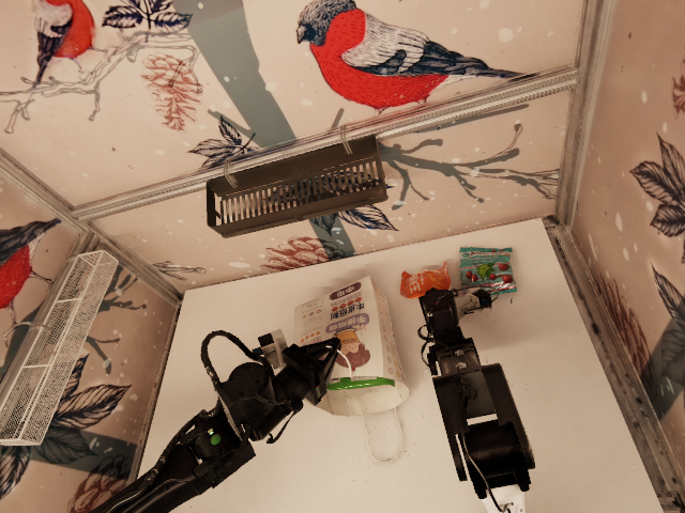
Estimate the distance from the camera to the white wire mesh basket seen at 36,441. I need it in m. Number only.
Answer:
0.771
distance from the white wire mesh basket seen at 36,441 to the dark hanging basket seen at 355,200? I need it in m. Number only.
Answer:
0.771
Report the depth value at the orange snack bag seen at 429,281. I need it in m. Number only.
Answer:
0.990
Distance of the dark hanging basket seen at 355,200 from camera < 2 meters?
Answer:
Yes.
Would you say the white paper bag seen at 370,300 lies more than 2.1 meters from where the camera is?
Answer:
No.
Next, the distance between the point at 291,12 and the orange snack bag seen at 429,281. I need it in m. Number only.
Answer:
0.641
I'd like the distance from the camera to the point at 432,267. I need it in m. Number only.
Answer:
1.083
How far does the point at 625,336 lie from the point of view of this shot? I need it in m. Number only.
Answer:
0.857
